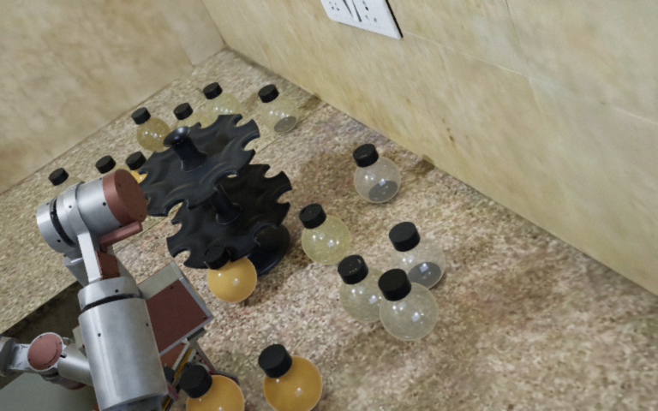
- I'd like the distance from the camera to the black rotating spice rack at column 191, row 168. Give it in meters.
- Approx. 1.24m
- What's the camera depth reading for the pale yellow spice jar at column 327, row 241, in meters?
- Approx. 1.23m
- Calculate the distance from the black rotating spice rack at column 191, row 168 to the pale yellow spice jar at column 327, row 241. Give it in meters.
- Approx. 0.25m
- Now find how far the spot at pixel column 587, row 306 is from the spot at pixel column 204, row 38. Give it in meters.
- Approx. 1.44m
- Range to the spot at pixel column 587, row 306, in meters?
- Approx. 1.00m
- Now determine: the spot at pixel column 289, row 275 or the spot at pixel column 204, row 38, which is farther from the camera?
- The spot at pixel column 204, row 38
